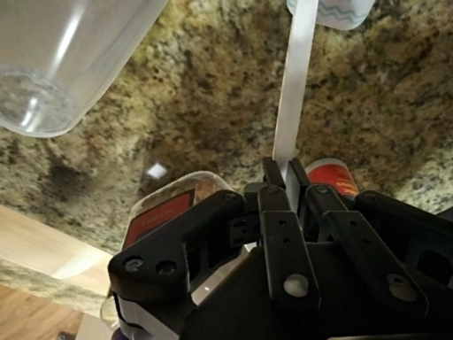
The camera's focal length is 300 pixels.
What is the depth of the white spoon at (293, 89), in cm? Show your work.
Real size ≈ 1.1 cm
Opposite edges: (281, 88), (304, 91)
Size in pixels = sqrt((304 - 281)^2 + (91 - 88)^2) = 23 px
Distance from the camera = focal length * real size / size in pixels = 300 * 1.1 / 23 = 14.3 cm
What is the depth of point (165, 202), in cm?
31.3
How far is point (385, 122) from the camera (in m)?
0.291
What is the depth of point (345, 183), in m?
0.289
